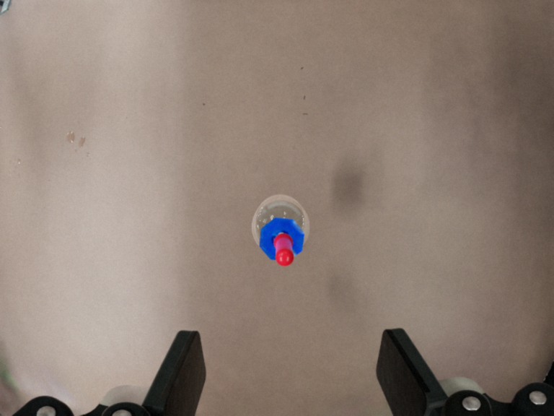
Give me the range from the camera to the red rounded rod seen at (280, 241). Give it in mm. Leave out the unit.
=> 217
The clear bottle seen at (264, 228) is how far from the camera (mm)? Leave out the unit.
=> 233
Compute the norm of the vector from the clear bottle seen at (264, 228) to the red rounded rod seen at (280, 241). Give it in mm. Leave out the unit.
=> 22
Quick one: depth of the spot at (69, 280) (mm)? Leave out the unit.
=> 353
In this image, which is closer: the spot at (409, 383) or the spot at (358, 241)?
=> spot at (409, 383)
